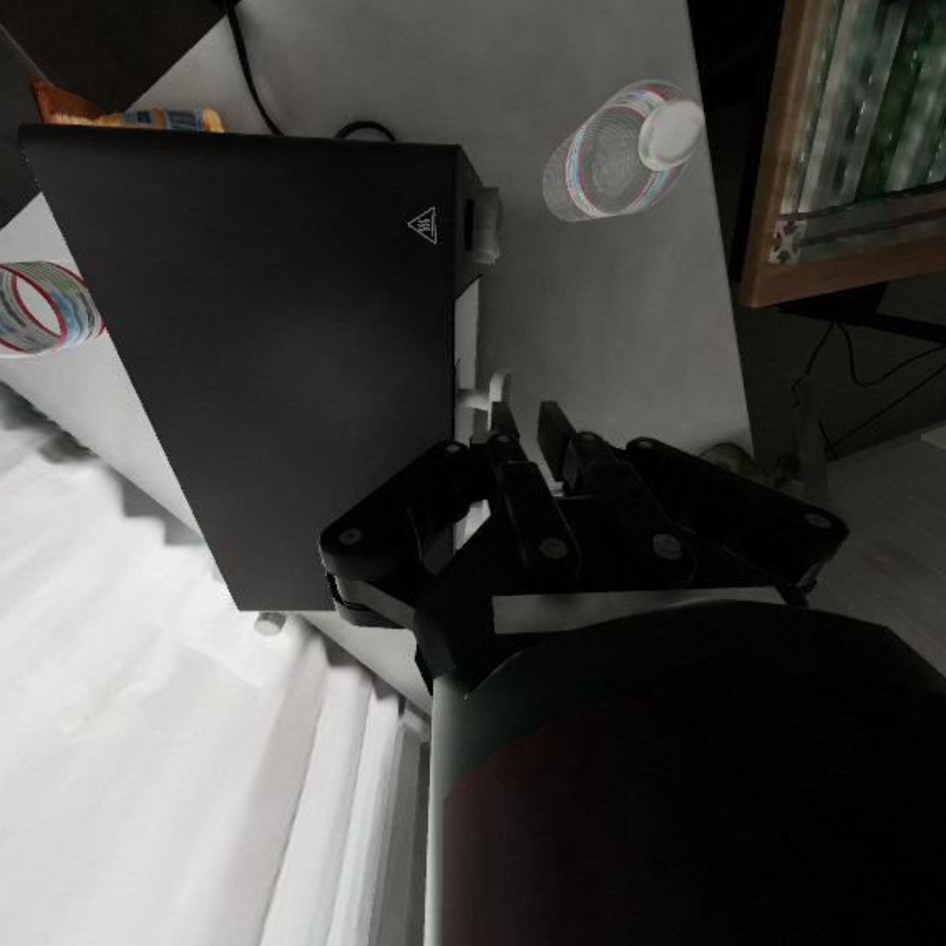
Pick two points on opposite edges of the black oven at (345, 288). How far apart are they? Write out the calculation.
Real span ≈ 24.7 cm
Endpoints: (134, 388), (502, 215)
Span in pixels = √((502 − 134)² + (388 − 215)²) = 407 px
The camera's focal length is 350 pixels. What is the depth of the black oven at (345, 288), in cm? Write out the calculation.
Depth = focal length × real span / span in pixels = 350 × 24.7 / 407 = 21.2 cm
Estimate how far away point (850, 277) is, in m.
0.390
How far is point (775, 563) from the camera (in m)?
0.086
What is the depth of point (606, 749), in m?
0.032
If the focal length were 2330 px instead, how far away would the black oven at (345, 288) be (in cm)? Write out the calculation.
Depth = focal length × real span / span in pixels = 2330 × 24.7 / 407 = 141.4 cm
